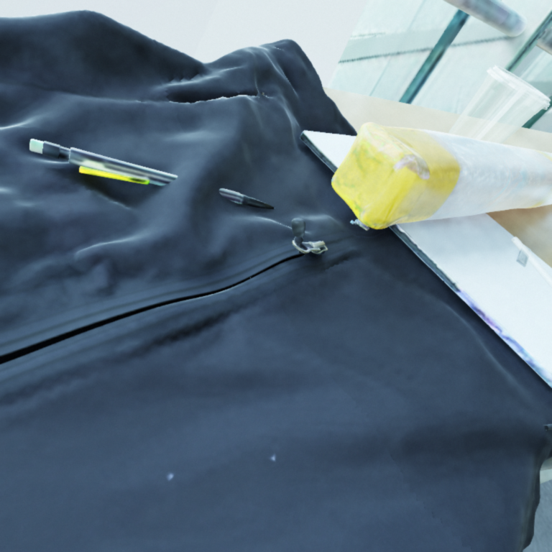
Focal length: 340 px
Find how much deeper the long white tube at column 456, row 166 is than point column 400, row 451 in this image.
Depth difference is 11.0 cm.
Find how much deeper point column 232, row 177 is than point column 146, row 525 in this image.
Depth difference is 12.6 cm.
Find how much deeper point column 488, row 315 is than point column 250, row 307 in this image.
Depth difference is 5.9 cm.
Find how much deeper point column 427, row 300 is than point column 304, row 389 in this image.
Depth difference is 7.7 cm.
